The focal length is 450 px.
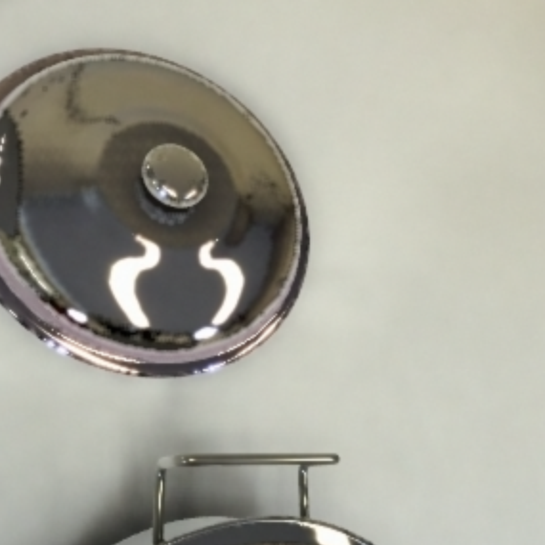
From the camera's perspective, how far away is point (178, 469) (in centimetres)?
10.7

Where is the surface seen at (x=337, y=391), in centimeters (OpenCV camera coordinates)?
(2.0, 3.7, 13.5)

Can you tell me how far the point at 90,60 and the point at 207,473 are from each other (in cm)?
11.0

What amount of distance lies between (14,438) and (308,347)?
0.264ft

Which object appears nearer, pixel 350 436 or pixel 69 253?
pixel 69 253

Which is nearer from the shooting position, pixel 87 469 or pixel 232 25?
pixel 87 469

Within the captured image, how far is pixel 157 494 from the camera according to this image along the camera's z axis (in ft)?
0.253

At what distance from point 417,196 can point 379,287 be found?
4.5cm

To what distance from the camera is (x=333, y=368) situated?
137 millimetres

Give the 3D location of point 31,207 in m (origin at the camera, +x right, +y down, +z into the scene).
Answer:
(-0.054, -0.014, 0.103)

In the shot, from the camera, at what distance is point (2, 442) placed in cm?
9.3

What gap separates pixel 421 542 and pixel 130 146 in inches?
5.58

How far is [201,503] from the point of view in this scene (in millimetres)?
107

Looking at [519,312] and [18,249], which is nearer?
[18,249]

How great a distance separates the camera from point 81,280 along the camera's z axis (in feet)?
0.337

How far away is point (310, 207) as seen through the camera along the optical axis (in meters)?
0.153

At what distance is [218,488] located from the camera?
0.110 meters
